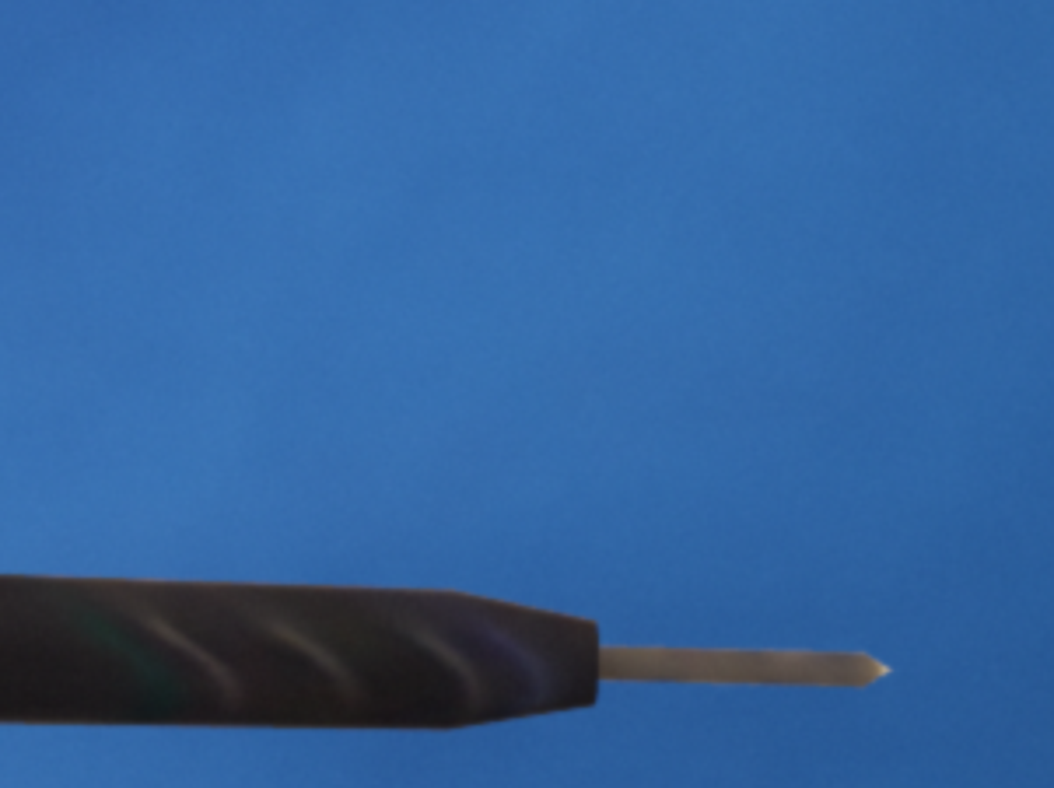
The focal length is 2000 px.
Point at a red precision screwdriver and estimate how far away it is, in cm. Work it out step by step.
Location: (89, 653)
Opposite edges: (17, 724), (20, 574)
Size in pixels = √((20 - 17)² + (724 - 574)²) = 150 px
Real size ≈ 1.1 cm
Depth = focal length · real size / size in pixels = 2000 · 1.1 / 150 = 14.7 cm
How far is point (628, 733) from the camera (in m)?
0.21
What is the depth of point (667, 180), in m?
0.22
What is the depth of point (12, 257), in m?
0.26
